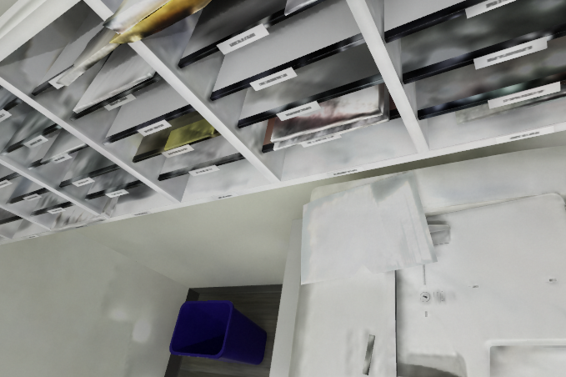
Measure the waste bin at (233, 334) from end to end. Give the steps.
Physical size: about 50.0 cm
Opposite edges: (175, 324), (266, 336)
Size in pixels = sqrt((266 - 175)^2 + (336 - 324)^2) = 92 px
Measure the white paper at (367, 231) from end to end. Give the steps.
Physical size: about 27.4 cm
Opposite edges: (301, 250), (425, 216)
Size in pixels = sqrt((425 - 301)^2 + (250 - 216)^2) = 129 px
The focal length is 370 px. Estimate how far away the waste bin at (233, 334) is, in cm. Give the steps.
Depth = focal length * physical size / size in pixels = 370 * 50.0 / 92 = 201.1 cm
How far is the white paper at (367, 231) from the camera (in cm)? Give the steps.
Depth = focal length * physical size / size in pixels = 370 * 27.4 / 129 = 78.6 cm
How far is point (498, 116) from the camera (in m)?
0.488
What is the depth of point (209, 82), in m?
0.531
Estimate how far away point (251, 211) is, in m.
1.437
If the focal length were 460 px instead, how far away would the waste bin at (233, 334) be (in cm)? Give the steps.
Depth = focal length * physical size / size in pixels = 460 * 50.0 / 92 = 250.0 cm
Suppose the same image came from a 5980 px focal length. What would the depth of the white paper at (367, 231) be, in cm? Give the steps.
Depth = focal length * physical size / size in pixels = 5980 * 27.4 / 129 = 1270.2 cm
